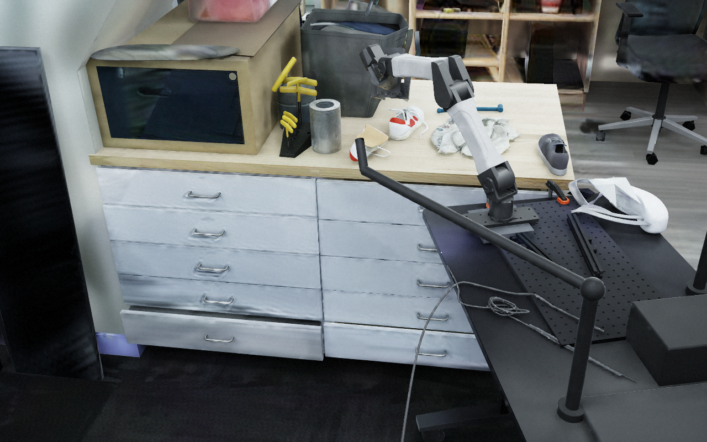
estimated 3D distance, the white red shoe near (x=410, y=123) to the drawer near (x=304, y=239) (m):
0.54
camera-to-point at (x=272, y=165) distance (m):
2.39
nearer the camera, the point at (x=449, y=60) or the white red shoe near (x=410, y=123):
point at (x=449, y=60)
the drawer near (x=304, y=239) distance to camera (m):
2.52
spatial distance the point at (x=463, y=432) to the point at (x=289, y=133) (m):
1.18
